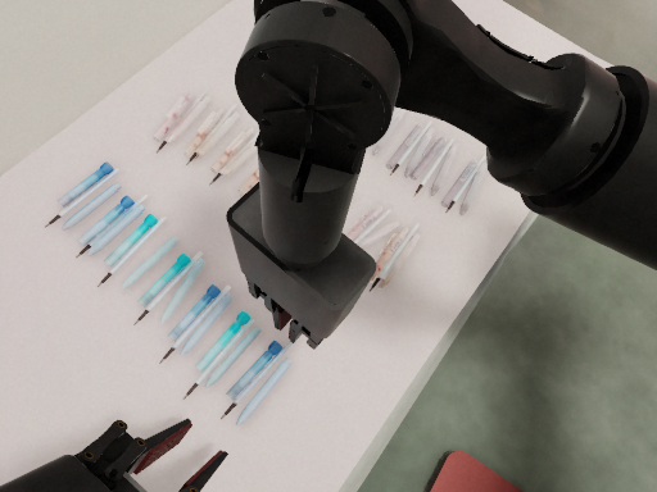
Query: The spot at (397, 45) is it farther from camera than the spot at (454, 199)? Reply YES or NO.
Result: NO.
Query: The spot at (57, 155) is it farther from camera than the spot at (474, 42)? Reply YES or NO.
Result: YES.
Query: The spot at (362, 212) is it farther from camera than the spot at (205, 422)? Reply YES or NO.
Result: YES.
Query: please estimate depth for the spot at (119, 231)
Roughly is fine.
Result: 57cm.
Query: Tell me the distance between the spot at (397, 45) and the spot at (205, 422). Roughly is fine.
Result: 44cm.
